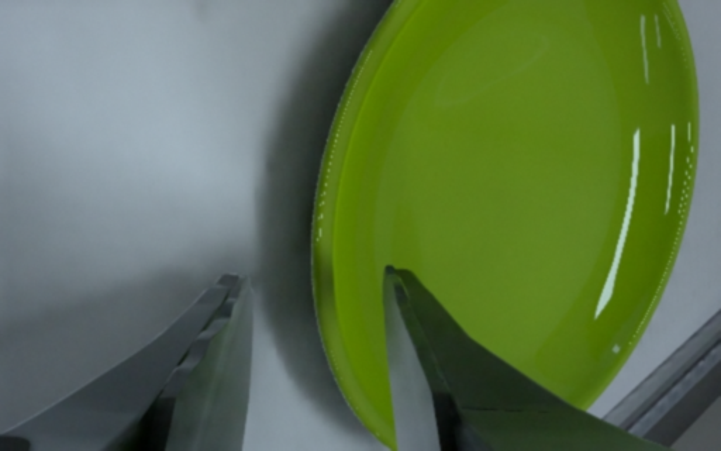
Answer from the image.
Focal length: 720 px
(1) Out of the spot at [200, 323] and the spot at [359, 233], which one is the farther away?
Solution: The spot at [359, 233].
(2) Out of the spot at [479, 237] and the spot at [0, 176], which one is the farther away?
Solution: The spot at [479, 237].
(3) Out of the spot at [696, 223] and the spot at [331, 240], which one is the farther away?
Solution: The spot at [696, 223].
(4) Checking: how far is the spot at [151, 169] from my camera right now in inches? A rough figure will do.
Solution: 6 inches.
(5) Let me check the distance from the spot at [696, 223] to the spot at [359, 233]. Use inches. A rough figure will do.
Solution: 7 inches.
